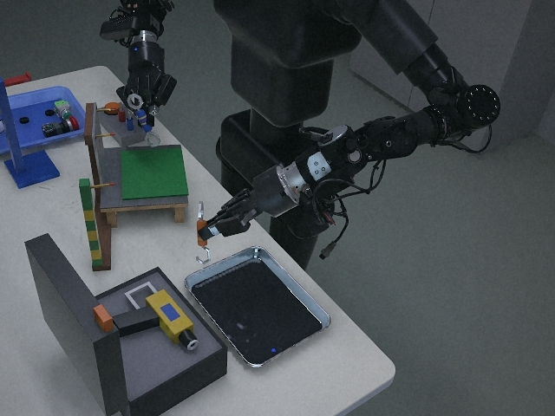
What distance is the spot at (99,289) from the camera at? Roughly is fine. 1.1 meters
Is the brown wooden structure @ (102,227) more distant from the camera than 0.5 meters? yes
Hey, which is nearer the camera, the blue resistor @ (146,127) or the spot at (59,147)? the blue resistor @ (146,127)
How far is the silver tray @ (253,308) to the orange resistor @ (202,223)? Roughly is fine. 0.2 meters
